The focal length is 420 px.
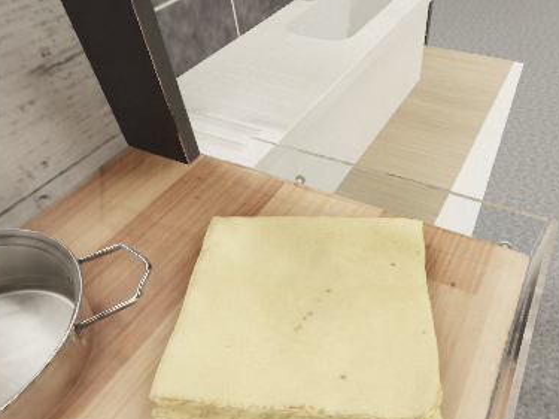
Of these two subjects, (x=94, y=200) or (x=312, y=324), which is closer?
(x=312, y=324)

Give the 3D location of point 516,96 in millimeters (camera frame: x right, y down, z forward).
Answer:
(821, -388, 1417)

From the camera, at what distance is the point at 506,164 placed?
115.8 centimetres

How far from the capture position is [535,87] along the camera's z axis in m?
1.447

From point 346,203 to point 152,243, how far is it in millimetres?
102

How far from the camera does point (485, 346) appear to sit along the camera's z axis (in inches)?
6.14

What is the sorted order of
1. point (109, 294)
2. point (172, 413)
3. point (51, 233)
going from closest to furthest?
point (172, 413) → point (109, 294) → point (51, 233)

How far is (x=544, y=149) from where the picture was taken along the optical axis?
3.893ft

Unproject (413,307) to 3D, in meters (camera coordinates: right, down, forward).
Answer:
(0.054, 0.040, 0.162)

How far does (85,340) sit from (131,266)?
0.048 metres

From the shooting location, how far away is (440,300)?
17.5 centimetres

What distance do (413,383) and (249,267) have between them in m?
0.088

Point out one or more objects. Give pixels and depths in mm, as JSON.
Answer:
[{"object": "yellow towel", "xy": [294, 293], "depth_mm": 181}]

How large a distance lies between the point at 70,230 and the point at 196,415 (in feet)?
0.440

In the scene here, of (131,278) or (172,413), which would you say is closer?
(172,413)

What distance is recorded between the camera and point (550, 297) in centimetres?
81.9

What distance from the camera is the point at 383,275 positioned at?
0.178 meters

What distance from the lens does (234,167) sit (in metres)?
0.265
